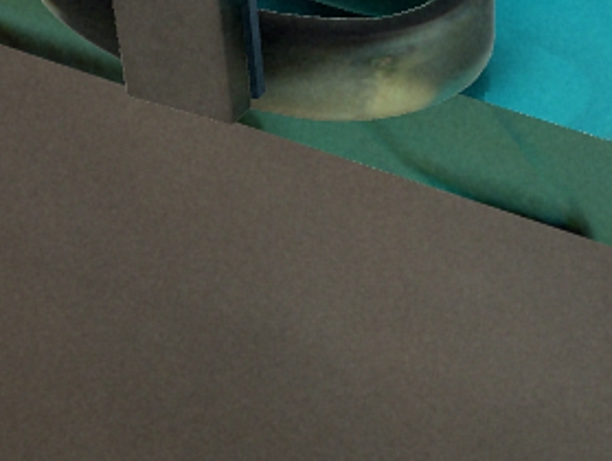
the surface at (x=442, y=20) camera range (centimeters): 42
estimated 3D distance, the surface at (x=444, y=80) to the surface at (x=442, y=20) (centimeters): 1
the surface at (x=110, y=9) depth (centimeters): 44
